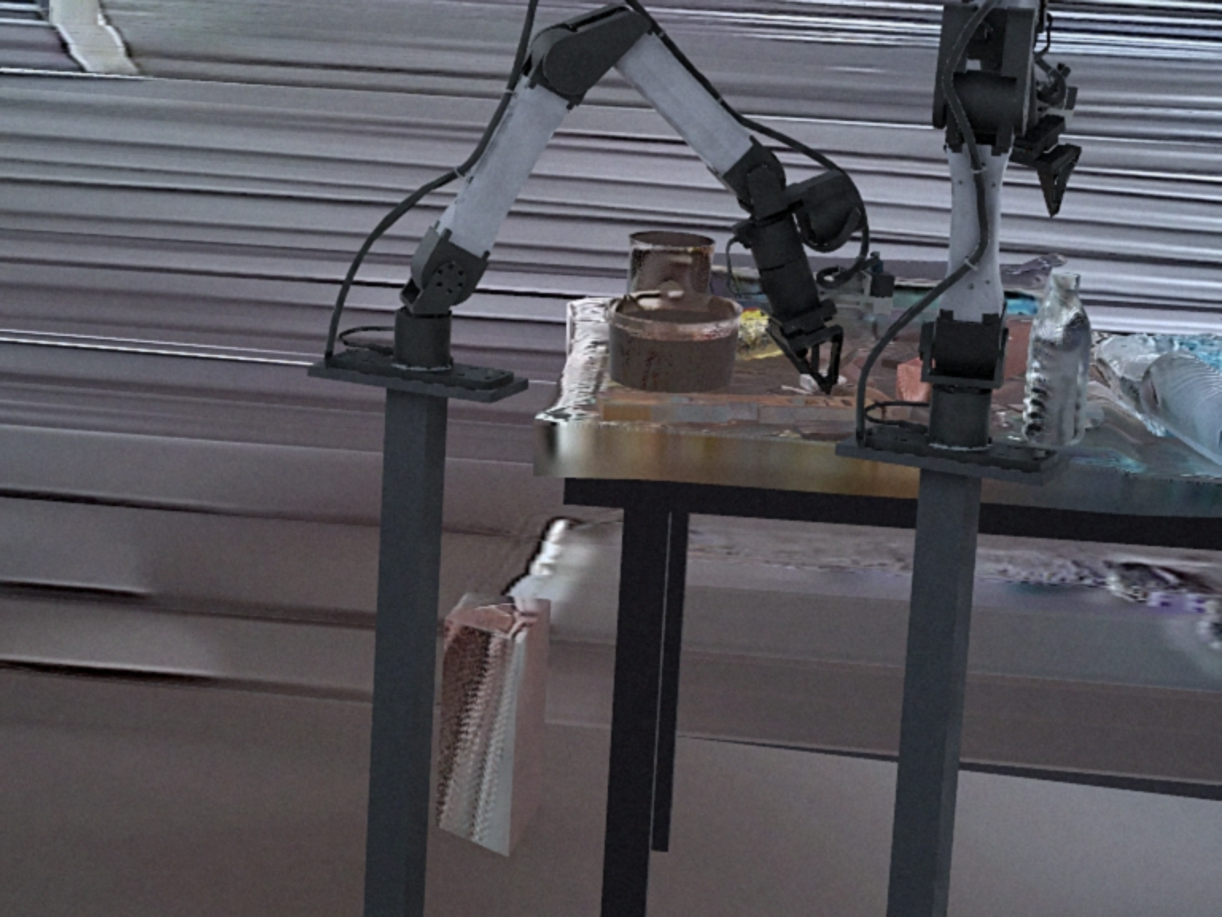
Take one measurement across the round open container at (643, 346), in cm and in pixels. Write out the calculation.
Physical size: about 14.2 cm
Edges: (609, 338), (736, 345)
Size in pixels = sqrt((736 - 609)^2 + (345 - 338)^2) = 127 px
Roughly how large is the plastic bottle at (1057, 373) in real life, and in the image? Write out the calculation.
Physical size: about 16.4 cm
Edges: (1051, 444), (1065, 289)
Size in pixels = sqrt((1065 - 1051)^2 + (444 - 289)^2) = 156 px
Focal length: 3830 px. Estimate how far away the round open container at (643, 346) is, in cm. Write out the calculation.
Depth = focal length * physical size / size in pixels = 3830 * 14.2 / 127 = 428.2 cm
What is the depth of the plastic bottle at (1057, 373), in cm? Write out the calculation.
Depth = focal length * physical size / size in pixels = 3830 * 16.4 / 156 = 402.6 cm
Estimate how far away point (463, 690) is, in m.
4.783
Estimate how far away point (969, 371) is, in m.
3.931
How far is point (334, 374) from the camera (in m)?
4.183
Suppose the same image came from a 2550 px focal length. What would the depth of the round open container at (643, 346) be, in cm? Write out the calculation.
Depth = focal length * physical size / size in pixels = 2550 * 14.2 / 127 = 285.1 cm
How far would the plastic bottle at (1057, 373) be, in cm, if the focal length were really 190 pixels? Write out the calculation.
Depth = focal length * physical size / size in pixels = 190 * 16.4 / 156 = 20.0 cm
